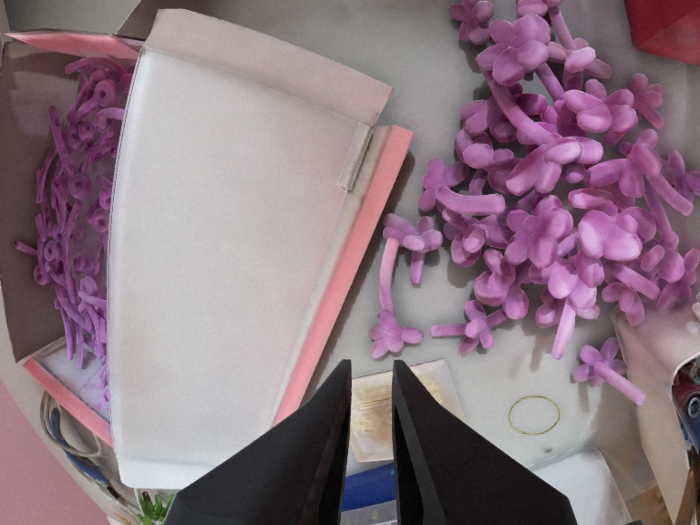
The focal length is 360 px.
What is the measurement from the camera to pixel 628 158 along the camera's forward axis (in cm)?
13.0

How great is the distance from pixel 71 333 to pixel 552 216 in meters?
0.41

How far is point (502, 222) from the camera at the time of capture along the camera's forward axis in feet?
0.55

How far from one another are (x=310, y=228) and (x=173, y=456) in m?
0.24

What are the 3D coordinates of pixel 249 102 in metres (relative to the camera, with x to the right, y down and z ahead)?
(-0.049, -0.078, 0.159)

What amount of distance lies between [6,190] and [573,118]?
0.39 metres

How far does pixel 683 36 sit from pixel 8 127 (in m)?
0.43

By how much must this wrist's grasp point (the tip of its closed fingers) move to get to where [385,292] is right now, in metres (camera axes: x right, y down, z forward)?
(0.013, -0.019, 0.092)

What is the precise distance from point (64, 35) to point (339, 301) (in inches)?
8.86

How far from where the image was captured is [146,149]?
153 mm

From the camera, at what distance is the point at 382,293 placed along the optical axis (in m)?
0.21

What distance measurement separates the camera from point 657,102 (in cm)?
12.8

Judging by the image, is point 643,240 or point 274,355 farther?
point 274,355

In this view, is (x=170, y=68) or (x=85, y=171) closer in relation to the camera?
(x=170, y=68)

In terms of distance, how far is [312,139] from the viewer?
178 millimetres

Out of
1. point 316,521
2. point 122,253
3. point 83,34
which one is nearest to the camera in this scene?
point 316,521

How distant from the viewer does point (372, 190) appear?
0.19m

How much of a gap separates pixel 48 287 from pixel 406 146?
37.0 cm

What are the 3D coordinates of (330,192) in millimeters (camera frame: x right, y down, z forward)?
(-11, -39, 196)

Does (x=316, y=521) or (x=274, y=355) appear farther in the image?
(x=274, y=355)

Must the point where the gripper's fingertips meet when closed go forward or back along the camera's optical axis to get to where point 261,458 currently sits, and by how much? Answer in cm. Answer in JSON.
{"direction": "back", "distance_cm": 6.0}

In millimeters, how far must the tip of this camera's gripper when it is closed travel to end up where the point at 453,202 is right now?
86

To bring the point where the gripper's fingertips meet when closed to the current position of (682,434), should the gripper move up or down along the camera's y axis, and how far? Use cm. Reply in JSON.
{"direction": "down", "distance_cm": 5.1}

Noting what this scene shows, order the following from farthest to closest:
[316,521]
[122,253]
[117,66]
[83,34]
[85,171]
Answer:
[85,171], [117,66], [122,253], [83,34], [316,521]

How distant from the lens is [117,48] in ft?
0.44

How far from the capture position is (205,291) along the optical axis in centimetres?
20.0

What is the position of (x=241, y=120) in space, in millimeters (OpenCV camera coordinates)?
(-54, -70, 162)
